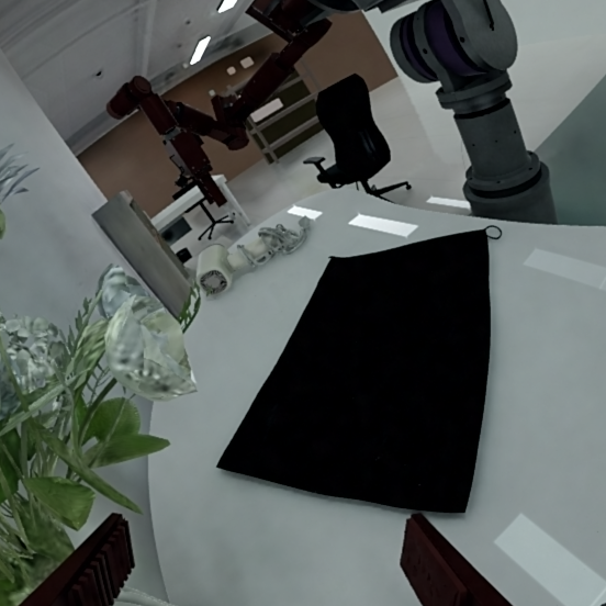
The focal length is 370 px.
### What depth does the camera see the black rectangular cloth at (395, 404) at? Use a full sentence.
Along the camera's viewing axis, the black rectangular cloth at (395, 404) is 30.6 cm out.

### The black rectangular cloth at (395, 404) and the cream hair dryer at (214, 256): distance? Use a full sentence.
The real-world distance between the black rectangular cloth at (395, 404) and the cream hair dryer at (214, 256) is approximately 50.7 cm.

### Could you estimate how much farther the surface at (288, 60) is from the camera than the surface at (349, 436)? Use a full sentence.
The front-to-back separation from the surface at (349, 436) back to the surface at (288, 60) is 44.2 cm.

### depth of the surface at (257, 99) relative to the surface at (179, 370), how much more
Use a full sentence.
How much farther the surface at (257, 99) is than the surface at (179, 370) from the camera: 71.9 cm.

